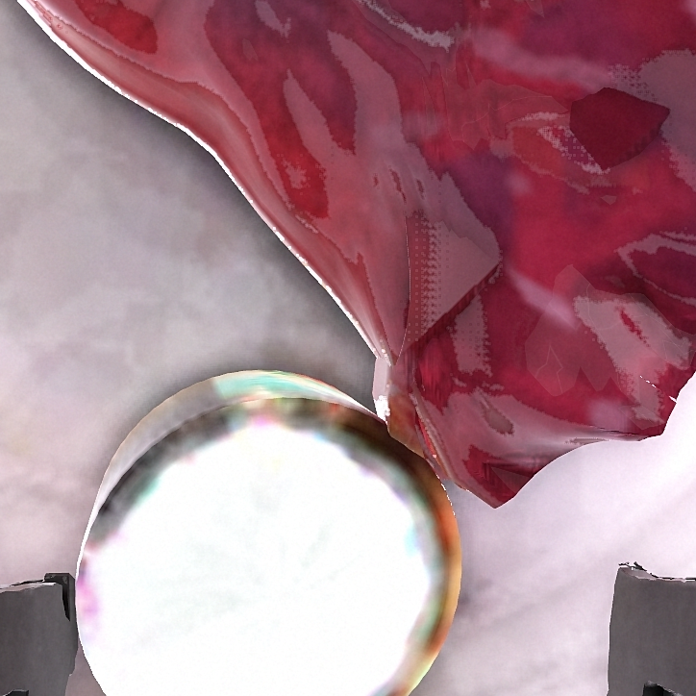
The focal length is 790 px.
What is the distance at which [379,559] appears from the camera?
0.093 meters

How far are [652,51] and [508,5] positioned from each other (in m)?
0.013

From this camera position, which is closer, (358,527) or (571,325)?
(571,325)

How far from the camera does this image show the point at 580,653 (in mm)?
121

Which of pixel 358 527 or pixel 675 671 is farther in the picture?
pixel 358 527

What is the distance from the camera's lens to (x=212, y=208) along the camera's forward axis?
0.108m

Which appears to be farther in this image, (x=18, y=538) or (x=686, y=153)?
(x=18, y=538)

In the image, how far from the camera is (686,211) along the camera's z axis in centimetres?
6.5

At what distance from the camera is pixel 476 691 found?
0.122 meters

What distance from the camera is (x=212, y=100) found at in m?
0.085

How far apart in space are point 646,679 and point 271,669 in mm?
42

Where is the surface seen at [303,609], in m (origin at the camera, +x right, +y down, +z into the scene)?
(-0.005, 0.031, 0.092)

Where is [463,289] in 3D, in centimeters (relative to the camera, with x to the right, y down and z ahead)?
(1.1, -0.6, 7.6)

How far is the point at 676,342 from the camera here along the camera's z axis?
0.241 ft

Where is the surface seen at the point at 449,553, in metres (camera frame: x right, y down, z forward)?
(0.013, 0.026, 0.098)

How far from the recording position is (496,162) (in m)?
0.073

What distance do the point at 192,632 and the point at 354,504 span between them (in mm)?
23

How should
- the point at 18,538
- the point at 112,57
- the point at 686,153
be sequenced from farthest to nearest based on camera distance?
the point at 18,538, the point at 112,57, the point at 686,153

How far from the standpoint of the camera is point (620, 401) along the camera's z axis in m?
0.071

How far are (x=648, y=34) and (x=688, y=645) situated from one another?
51 millimetres

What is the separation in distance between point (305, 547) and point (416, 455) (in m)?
0.017

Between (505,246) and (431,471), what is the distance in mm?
34

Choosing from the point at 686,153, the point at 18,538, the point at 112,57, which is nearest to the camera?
the point at 686,153
